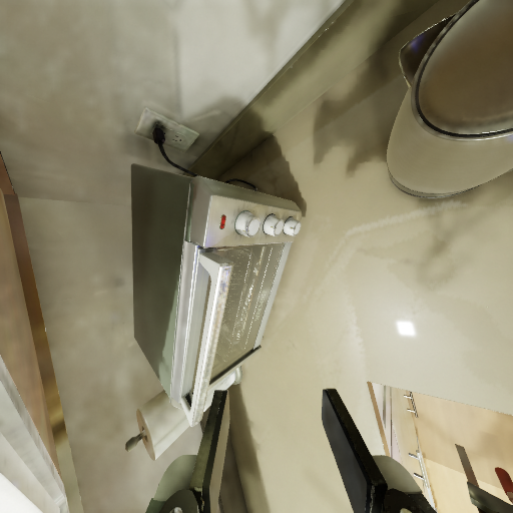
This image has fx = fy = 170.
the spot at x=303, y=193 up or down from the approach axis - up
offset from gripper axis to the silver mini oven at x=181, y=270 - left by 0.127 m, then up by 0.038 m
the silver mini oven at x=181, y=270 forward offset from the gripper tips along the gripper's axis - 0.171 m
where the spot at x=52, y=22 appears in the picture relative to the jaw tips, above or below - above
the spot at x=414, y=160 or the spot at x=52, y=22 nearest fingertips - the spot at x=414, y=160
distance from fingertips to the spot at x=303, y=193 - 0.402 m
